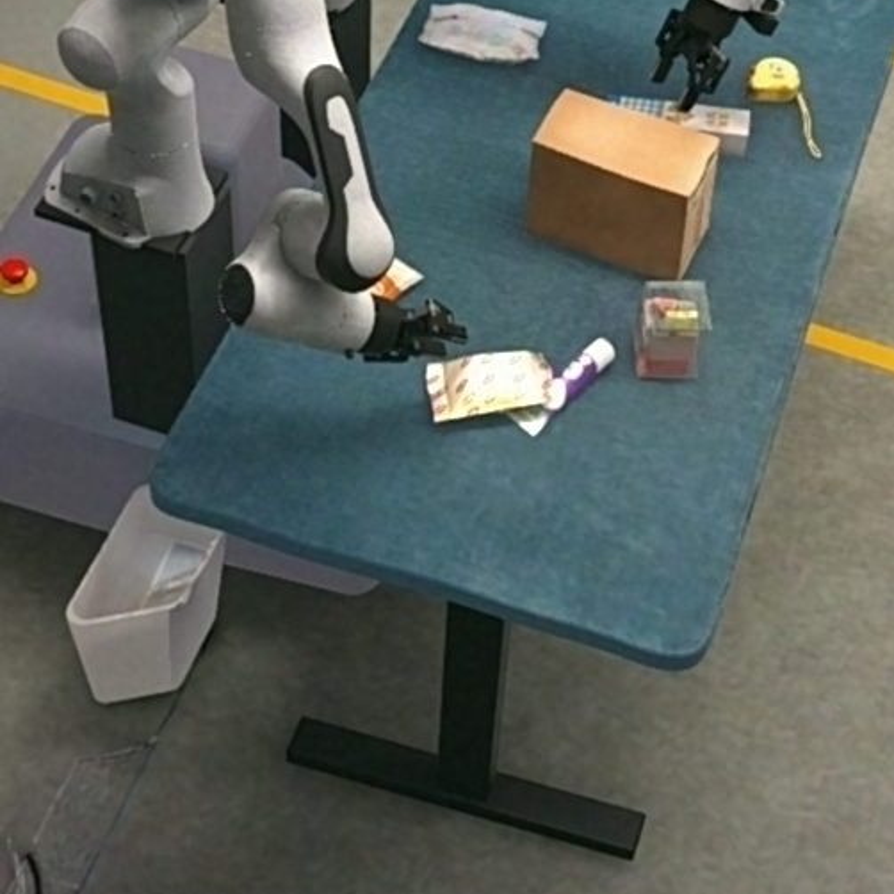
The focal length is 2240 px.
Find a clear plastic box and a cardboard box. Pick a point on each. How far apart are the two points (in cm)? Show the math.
Clear plastic box: at (666, 342), depth ~ 289.1 cm
Cardboard box: at (602, 203), depth ~ 300.6 cm
Difference across the image ~ 20.5 cm
Depth difference = 300.6 - 289.1 = 11.5 cm
Straight-line distance = sqrt(difference across the image**2 + depth difference**2) = sqrt(20.5**2 + 11.5**2) = 23.5 cm
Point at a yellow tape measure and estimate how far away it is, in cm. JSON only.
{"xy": [770, 79], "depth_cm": 330.7}
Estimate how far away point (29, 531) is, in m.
3.576
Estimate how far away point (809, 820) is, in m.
3.389
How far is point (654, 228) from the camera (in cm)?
300.2
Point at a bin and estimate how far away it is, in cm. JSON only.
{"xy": [132, 629], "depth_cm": 322.8}
